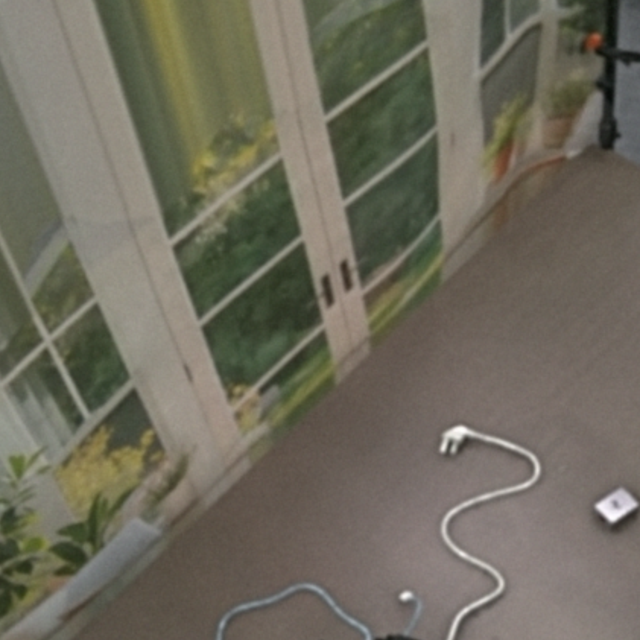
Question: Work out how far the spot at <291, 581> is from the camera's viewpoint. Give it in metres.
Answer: 2.14 meters

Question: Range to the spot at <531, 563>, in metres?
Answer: 2.11 meters

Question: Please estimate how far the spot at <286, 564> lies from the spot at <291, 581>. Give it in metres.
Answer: 0.03 meters

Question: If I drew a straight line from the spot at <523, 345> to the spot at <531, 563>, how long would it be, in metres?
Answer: 0.41 meters

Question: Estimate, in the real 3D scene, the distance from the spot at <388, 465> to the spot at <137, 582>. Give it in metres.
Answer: 0.42 meters

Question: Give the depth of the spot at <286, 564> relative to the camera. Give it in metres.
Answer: 2.16 meters

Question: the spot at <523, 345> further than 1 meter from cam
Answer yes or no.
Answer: Yes

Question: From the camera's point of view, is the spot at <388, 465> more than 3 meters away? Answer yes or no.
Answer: No

